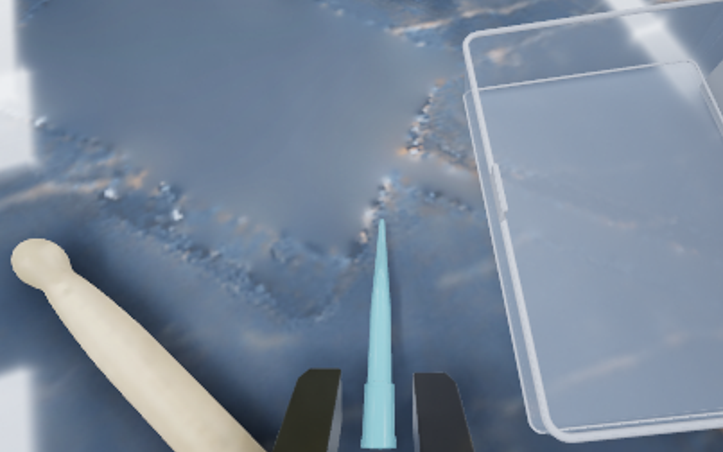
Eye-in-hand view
How far into the scene is the wooden stick located at x=160, y=400, counting from the camera? Reply in plain English. Measured from the camera, the wooden stick located at x=160, y=400 is 5.1in away.
Give me the depth of point x=496, y=348. Reply in plain English. Along the camera's viewing axis, point x=496, y=348 is 5.7in out.
Judging from the image, how far is the wooden stick located at x=160, y=400 from point x=496, y=348? Reply in plain English. The direct distance between the wooden stick located at x=160, y=400 and point x=496, y=348 works out to 3.7in.
Give the depth of point x=280, y=49 relative to the camera. Reply in plain English. The z-distance from the camera to point x=280, y=49 is 7.7in.
Are the camera and point x=375, y=38 separated by more than 10in? no
Estimate, in the real 3D scene, the distance from point x=58, y=133 to point x=212, y=253. Reply in plain English. distance from point x=58, y=133 to point x=212, y=253 is roughly 3.2in
